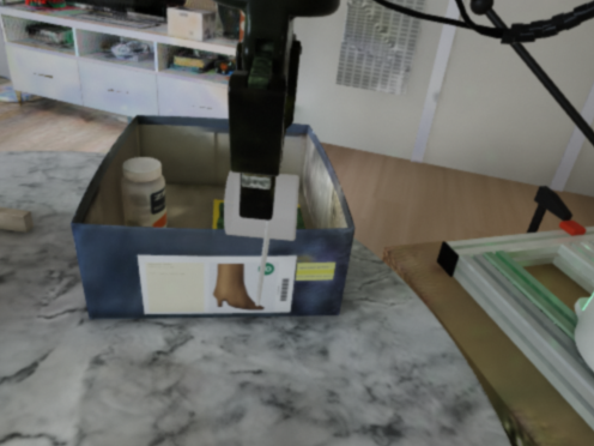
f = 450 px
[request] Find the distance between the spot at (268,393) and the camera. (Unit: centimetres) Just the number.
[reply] 42.2
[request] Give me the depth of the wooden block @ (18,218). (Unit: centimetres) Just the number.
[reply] 57.9
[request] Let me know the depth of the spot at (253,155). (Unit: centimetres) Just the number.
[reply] 23.4
